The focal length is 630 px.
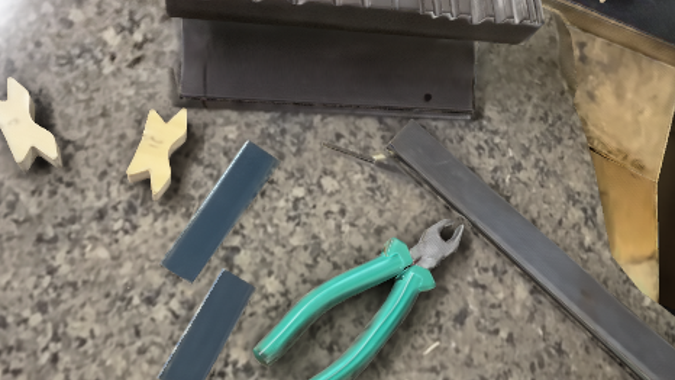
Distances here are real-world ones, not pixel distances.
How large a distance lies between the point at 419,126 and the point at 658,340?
0.223 meters

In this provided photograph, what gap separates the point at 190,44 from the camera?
41.9 cm

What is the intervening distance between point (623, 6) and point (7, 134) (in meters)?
0.480

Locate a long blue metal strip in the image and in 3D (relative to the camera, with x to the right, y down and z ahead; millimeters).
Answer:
(239,179), at (-64, -7, 411)

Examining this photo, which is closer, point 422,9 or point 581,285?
point 422,9

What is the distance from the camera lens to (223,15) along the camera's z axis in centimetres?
38.7

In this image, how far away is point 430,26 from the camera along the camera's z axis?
0.414 m

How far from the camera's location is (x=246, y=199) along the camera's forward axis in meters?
0.408

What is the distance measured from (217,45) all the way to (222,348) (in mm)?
199

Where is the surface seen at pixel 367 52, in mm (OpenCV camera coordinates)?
(21, -97, 448)

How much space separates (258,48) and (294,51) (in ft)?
0.083

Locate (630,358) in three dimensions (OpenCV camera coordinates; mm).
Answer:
(200, 115, 431)

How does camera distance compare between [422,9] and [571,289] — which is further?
[571,289]

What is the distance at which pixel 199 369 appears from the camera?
14.55 inches

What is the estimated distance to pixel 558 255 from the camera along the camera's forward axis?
17.38 inches

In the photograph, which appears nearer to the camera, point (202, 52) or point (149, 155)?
point (149, 155)

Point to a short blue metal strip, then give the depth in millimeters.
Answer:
[193,350], 372 millimeters

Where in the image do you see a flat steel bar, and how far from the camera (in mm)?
(462,186), 440 mm

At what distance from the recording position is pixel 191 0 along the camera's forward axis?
0.371m

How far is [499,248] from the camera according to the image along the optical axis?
43.8cm
